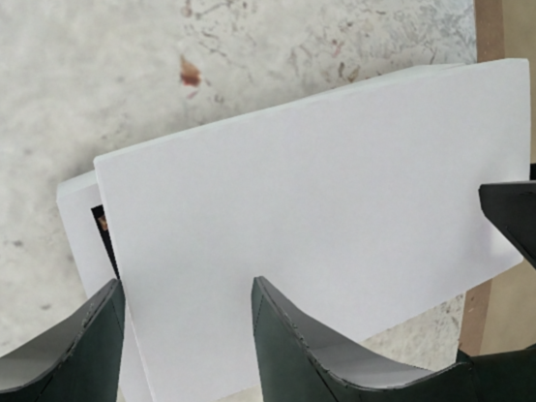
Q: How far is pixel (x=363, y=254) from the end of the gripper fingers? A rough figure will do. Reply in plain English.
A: Measured at the fingertips, my distance to pixel (x=363, y=254) is 0.07m.
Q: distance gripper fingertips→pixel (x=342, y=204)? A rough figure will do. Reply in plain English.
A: The gap between the jaw tips and pixel (x=342, y=204) is about 0.06m.
